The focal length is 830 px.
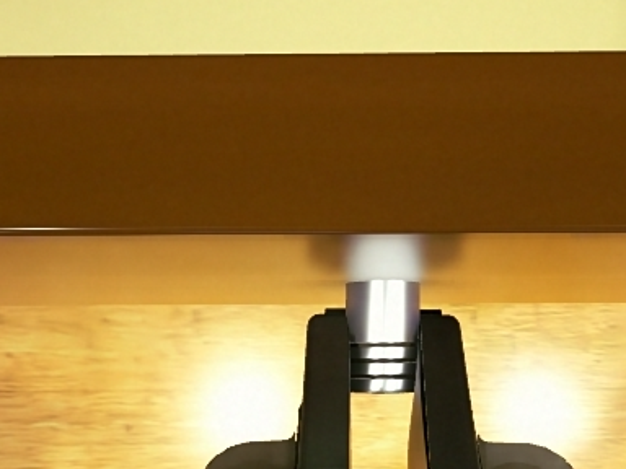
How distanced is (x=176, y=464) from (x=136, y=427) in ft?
0.25

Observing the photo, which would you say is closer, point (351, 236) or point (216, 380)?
point (351, 236)

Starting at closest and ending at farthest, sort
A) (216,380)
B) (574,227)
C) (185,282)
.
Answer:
(574,227) → (185,282) → (216,380)

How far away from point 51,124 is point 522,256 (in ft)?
0.17

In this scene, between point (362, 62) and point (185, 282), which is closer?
point (362, 62)

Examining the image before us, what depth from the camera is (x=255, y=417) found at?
113.1 centimetres

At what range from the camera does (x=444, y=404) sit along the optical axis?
111 millimetres

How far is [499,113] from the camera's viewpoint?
0.07 m

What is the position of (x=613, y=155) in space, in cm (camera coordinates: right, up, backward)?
(2.7, 0.7, -7.3)

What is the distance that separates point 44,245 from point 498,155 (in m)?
0.04

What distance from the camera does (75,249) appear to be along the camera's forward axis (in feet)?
0.28

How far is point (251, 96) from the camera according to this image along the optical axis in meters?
0.08

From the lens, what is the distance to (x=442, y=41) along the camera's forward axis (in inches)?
7.32

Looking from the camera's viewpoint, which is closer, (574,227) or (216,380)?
(574,227)

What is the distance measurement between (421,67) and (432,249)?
20mm

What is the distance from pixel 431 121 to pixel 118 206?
0.095 ft

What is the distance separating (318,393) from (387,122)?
51 millimetres

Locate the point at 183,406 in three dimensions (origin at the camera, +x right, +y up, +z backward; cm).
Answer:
(-17.8, -23.7, -114.0)

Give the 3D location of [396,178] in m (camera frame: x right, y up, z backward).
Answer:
(0.007, 0.005, -0.074)

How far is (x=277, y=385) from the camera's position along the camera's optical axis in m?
1.14

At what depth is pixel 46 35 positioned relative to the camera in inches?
7.56

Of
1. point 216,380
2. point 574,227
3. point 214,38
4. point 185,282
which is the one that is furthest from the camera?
point 216,380

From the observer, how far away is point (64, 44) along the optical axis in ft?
0.63
